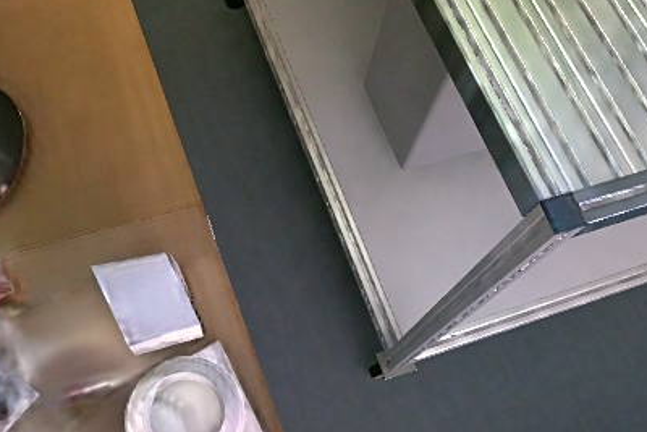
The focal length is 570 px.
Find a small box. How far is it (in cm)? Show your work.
Position in the image: (136, 303)
Edges: (131, 259), (169, 346)
Apparent size = sqrt((169 - 131)**2 + (346 - 259)**2) = 95 px
Real size ~ 9.6 cm
Depth = focal length * real size / apparent size = 570 * 9.6 / 95 = 57.6 cm
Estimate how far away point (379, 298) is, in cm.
129.4
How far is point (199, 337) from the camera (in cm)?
59.8
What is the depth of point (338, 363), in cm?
137.8
